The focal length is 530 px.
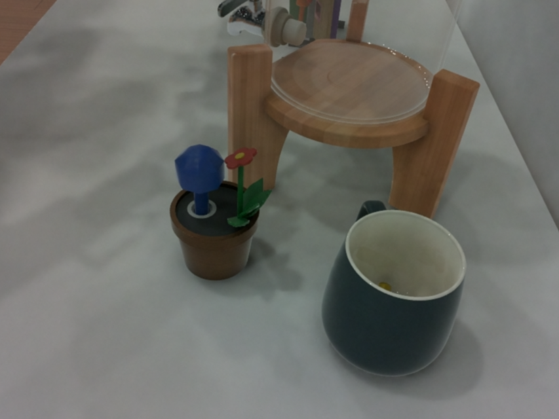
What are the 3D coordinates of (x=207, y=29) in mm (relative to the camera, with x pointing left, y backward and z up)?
(100, -745, 251)

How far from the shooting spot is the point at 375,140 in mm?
406

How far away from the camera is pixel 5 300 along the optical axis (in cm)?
39.6

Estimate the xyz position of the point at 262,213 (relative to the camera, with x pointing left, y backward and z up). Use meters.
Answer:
(0.015, -0.482, -0.003)

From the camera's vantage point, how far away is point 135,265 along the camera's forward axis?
0.43 m

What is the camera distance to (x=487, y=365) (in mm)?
380

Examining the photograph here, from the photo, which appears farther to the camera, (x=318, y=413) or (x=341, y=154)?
(x=341, y=154)

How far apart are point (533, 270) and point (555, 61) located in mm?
237

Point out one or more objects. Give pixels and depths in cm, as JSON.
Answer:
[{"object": "dark teal cup", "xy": [417, 287], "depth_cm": 40.5}, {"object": "pot", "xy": [216, 238], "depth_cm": 38.0}, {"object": "wooden dispenser stand", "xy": [423, 165], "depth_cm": 45.0}, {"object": "blue faceted bulb", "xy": [198, 168], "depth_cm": 36.4}]

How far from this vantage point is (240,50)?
40.5cm

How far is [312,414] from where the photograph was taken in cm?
34.6

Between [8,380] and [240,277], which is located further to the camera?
[240,277]

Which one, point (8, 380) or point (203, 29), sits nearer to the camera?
point (8, 380)

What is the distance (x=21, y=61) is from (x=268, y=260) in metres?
0.43

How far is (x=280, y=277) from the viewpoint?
1.405ft

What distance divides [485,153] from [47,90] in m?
0.49

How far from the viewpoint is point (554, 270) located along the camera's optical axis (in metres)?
0.45

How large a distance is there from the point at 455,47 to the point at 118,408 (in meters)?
0.66
